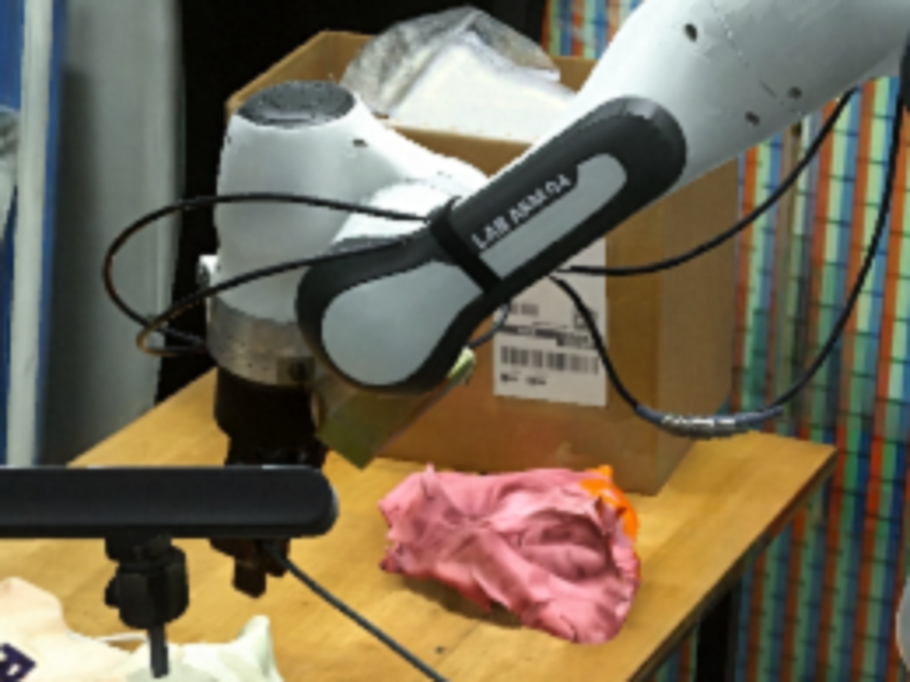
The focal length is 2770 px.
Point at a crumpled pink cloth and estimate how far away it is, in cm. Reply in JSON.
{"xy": [491, 554], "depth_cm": 217.3}
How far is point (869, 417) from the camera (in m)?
2.799
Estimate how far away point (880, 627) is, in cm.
288.7
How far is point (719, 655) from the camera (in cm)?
256.3
